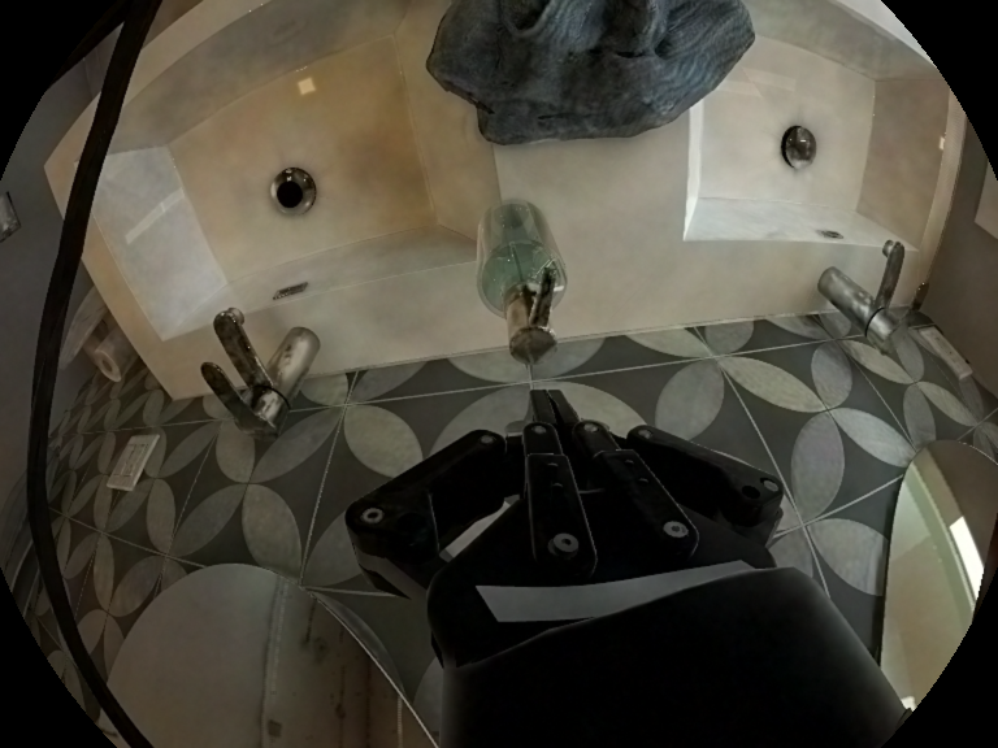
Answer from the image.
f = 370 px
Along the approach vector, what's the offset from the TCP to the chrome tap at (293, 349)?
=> 22.9 cm
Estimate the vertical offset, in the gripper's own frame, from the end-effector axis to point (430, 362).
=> Down by 6.9 cm
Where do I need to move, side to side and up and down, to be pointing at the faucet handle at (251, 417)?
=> Left by 25.9 cm, down by 7.2 cm
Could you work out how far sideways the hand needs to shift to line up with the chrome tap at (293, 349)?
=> Left by 25.2 cm
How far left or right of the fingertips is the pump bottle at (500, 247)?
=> Left by 1.4 cm
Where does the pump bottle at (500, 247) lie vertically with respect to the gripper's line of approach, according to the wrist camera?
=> Up by 7.2 cm
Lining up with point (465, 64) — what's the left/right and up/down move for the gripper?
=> Left by 4.1 cm, up by 22.8 cm
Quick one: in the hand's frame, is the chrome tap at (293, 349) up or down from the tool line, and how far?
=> Down by 3.2 cm
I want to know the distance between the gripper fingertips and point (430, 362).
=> 30.8 cm
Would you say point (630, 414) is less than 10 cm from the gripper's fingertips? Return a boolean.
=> False
